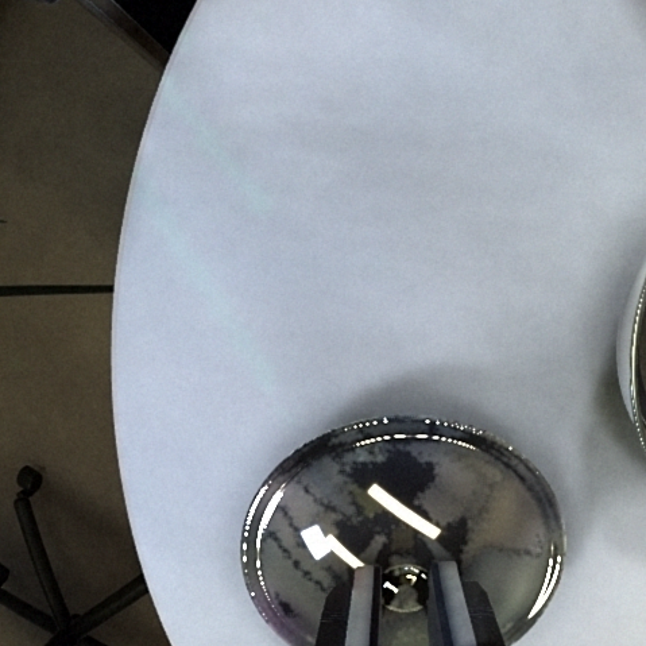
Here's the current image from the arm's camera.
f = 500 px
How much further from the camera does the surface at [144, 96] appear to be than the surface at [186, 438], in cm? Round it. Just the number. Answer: 73
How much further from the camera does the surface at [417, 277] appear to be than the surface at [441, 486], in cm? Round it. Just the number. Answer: 2
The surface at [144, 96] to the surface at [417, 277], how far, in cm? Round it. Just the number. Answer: 94
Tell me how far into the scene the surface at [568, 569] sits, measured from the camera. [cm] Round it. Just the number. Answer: 14
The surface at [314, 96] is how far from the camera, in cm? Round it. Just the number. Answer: 14
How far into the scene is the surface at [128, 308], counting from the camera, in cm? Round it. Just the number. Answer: 15
